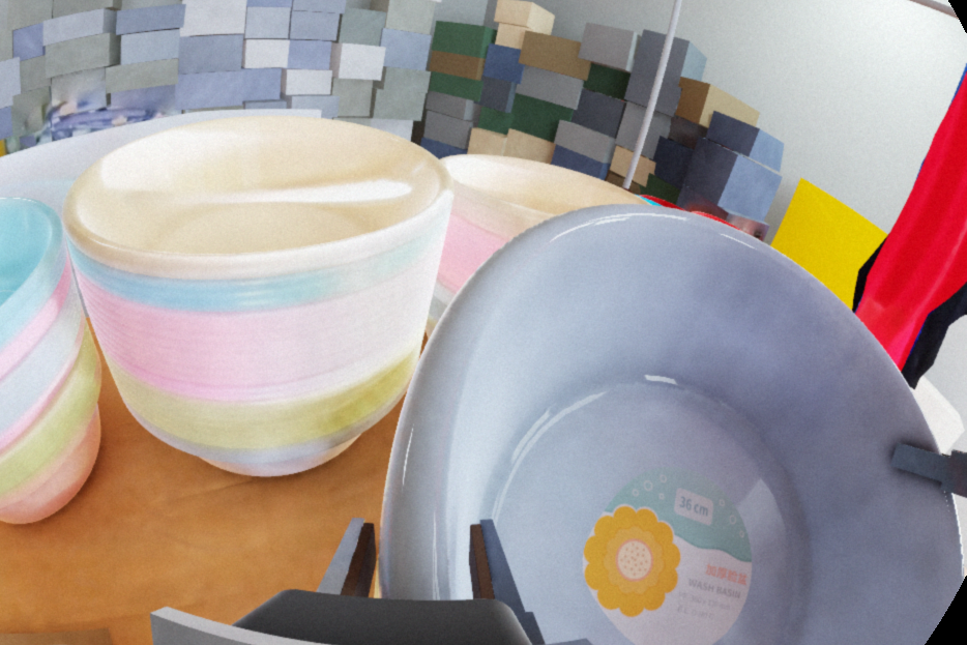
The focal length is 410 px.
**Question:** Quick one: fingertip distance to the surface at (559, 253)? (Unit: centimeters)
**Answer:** approximately 13.5 centimeters

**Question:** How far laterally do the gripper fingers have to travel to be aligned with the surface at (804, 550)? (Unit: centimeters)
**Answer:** right: 28.3 centimeters

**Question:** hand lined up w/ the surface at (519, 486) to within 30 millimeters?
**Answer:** no

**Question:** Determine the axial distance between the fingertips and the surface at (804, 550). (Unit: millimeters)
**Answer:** approximately 67 millimeters

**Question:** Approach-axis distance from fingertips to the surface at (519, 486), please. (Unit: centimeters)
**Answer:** approximately 10.9 centimeters

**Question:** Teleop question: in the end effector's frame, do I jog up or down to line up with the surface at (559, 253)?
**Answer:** up

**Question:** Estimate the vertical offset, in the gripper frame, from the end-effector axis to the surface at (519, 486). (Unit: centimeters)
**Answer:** down: 3.6 centimeters

